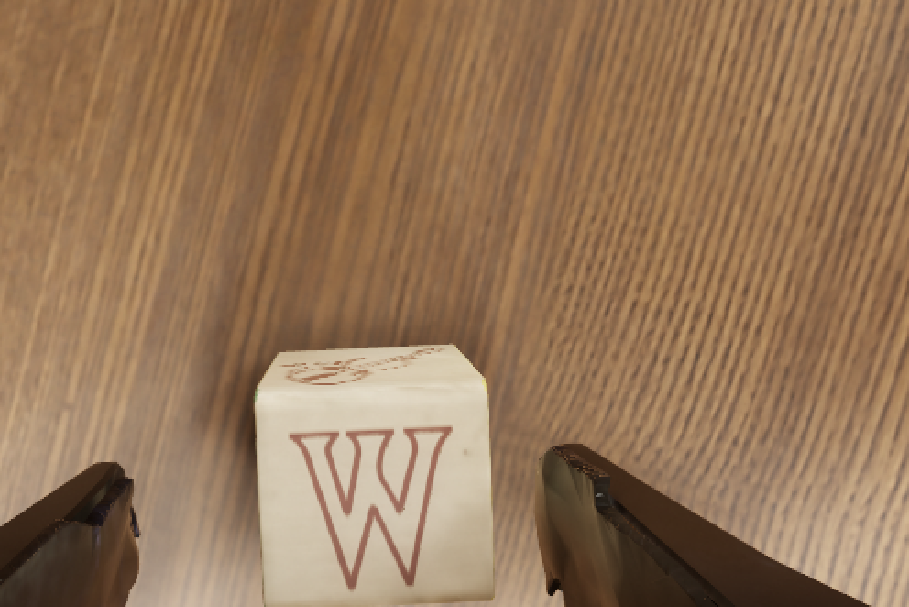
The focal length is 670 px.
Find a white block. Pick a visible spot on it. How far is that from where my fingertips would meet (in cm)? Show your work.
Where the fingertips would meet: pixel (340, 485), depth ≈ 9.6 cm
White block: pixel (394, 477), depth ≈ 8.6 cm
Ahead = object depth - fingertip depth = 8.6 - 9.6 = -1.0 cm
Right of the fingertips ≈ 0.7 cm
Down from the fingertips ≈ -0.4 cm
Straight-line distance = √(ahead² + right² + down²) = √((-1.0)² + 0.7² + (-0.4)²) = 1.3 cm
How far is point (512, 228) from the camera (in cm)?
11.6
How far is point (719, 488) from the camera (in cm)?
11.7
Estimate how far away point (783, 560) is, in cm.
11.8
